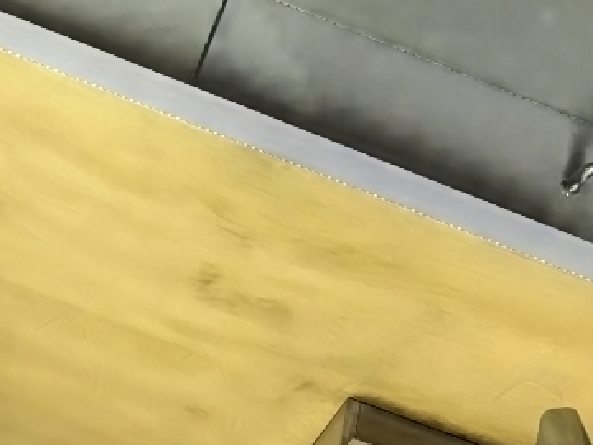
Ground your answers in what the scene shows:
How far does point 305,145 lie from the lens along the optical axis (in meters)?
0.534

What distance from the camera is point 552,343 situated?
59.5cm

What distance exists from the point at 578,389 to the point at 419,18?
0.265 meters

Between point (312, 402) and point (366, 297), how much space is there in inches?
5.32

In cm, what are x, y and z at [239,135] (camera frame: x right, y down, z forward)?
(-3.2, -4.7, 52.1)

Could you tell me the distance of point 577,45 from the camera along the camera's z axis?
0.724 m

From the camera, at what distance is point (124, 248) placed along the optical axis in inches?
23.87

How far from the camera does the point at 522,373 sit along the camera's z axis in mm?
622

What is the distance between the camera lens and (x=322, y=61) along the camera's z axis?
2.012ft

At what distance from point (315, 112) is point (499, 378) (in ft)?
0.676

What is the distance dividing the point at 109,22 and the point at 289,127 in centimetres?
13.4

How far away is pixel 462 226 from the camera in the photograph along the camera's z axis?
0.539 metres

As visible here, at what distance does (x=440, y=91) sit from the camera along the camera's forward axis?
635 millimetres

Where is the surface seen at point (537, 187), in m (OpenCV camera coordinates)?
(0.145, -0.022, 0.611)

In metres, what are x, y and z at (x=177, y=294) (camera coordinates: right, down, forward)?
(-0.080, 0.047, 0.632)

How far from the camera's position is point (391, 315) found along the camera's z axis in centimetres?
60.5
